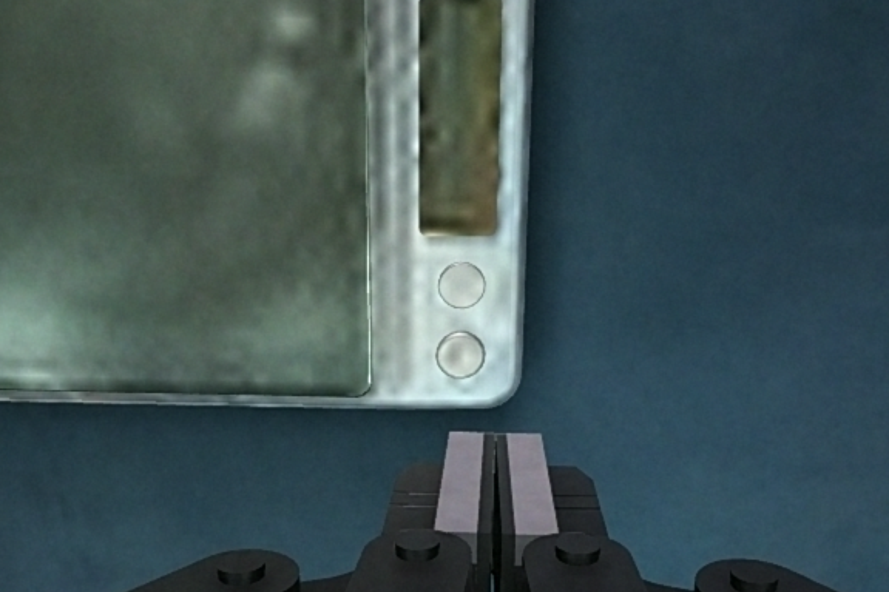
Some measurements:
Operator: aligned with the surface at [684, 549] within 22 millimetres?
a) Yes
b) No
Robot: b
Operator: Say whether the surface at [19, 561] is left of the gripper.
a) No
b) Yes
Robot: b
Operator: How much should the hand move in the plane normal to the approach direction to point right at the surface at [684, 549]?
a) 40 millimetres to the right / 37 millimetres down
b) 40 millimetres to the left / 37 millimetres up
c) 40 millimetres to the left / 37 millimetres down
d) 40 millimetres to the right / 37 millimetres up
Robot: a
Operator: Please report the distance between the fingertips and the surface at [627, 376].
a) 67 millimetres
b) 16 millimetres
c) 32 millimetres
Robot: a
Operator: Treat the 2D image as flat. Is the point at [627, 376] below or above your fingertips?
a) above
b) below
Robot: a
